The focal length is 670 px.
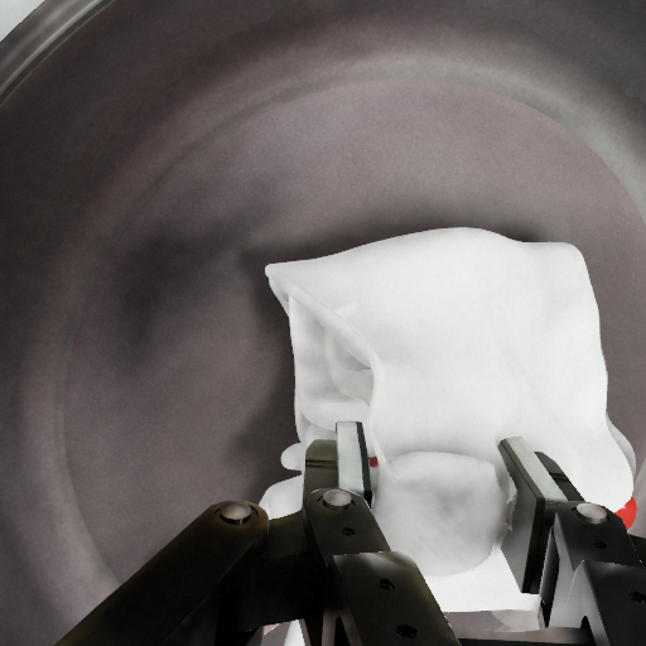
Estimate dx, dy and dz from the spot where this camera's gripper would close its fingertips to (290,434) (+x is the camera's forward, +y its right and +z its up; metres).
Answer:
(0.057, -0.036, -0.003)

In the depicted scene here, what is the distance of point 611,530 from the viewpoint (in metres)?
0.120

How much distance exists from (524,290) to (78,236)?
12.7cm

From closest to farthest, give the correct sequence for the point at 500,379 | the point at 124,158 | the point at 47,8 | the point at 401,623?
1. the point at 401,623
2. the point at 47,8
3. the point at 500,379
4. the point at 124,158

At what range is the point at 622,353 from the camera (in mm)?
254

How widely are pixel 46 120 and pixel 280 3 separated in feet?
0.222

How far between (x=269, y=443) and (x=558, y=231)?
0.124 meters

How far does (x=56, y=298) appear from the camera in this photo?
193 millimetres

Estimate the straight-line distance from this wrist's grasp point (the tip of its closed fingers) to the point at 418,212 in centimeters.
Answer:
8.5

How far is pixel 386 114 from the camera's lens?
206 mm

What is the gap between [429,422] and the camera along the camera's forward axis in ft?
0.492

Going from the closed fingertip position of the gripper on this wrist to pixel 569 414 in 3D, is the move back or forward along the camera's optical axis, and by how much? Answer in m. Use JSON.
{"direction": "forward", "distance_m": 0.020}

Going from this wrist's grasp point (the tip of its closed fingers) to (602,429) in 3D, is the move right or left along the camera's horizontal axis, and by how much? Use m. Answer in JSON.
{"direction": "right", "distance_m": 0.057}

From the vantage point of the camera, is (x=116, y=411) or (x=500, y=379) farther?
(x=116, y=411)

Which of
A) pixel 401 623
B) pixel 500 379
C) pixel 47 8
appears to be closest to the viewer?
pixel 401 623

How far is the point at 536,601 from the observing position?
0.216 meters

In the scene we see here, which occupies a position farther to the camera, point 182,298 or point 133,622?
point 182,298

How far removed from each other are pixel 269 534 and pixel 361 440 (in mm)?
38

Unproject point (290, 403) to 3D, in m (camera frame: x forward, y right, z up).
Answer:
(0.223, -0.011, -0.027)

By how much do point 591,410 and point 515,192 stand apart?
0.077 m

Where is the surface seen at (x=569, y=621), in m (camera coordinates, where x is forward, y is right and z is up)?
(0.106, 0.039, -0.047)

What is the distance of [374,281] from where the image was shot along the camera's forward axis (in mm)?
172

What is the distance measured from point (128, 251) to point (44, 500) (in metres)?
0.083

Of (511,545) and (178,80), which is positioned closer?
(511,545)

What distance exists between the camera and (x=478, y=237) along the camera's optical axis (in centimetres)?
18.3

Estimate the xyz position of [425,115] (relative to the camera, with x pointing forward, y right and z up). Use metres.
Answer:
(0.209, 0.032, 0.065)

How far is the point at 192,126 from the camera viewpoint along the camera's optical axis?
0.190 meters
